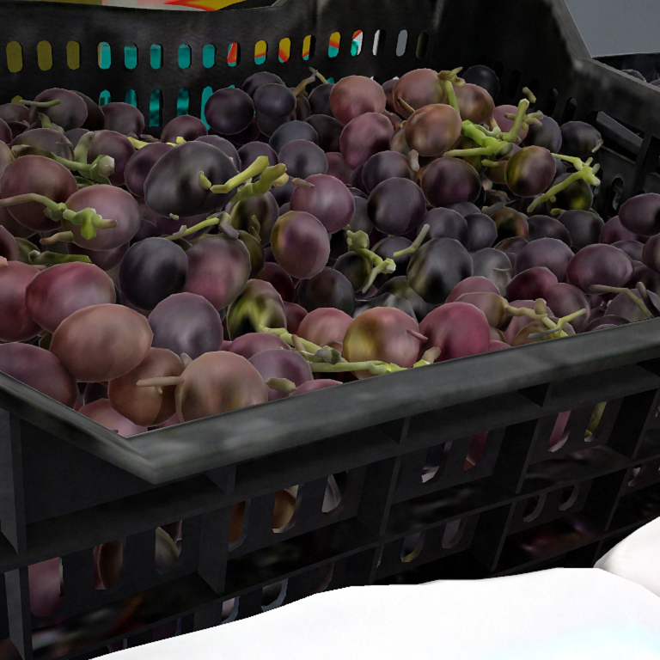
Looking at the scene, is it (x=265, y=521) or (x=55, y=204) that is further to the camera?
(x=55, y=204)

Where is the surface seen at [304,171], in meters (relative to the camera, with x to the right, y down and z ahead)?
(-0.012, -0.076, 0.517)

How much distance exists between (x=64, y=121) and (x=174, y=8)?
5.024ft

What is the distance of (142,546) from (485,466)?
11.5cm

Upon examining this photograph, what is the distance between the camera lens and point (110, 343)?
0.964 feet

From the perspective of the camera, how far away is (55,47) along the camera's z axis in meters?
0.556

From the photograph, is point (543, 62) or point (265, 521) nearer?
point (265, 521)

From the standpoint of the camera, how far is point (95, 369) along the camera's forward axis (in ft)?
0.970

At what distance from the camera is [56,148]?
0.446 m

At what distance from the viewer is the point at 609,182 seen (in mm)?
603

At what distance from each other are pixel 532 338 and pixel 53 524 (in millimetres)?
200

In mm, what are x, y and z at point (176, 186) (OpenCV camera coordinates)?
(-57, -53, 401)

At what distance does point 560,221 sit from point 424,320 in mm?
197

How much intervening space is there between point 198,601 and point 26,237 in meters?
0.207

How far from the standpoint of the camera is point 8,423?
0.215 meters

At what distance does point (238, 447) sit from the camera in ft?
0.813

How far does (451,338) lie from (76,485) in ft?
0.520

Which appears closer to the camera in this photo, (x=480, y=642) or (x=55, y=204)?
(x=480, y=642)

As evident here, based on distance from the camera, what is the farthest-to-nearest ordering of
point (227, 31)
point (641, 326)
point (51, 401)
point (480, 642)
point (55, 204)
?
point (227, 31) > point (55, 204) > point (641, 326) > point (51, 401) > point (480, 642)

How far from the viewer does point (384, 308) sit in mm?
374

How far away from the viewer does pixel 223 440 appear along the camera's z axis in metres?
0.249

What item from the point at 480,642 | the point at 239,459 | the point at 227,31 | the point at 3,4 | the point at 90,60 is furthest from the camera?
the point at 227,31

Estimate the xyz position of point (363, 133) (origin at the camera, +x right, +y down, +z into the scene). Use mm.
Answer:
(17, -98, 537)
